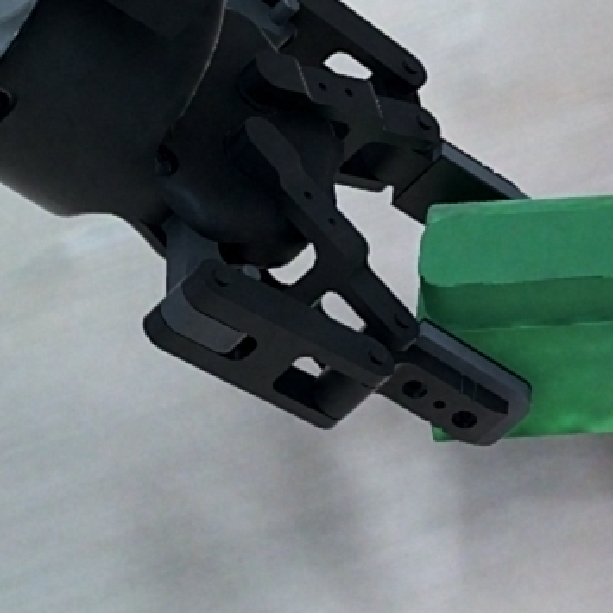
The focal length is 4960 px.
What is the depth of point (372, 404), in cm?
134.6
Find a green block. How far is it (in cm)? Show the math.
Position in the image: (584, 308)
Edge pixels: (542, 198), (555, 434)
Size in the image = √((555 − 542)² + (434 − 198)²) = 236 px
Physical size ≈ 6.3 cm
Depth = focal length × physical size / size in the image = 4960 × 6.3 / 236 = 132.4 cm
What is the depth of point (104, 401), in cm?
135.6
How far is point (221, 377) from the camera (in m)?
1.23
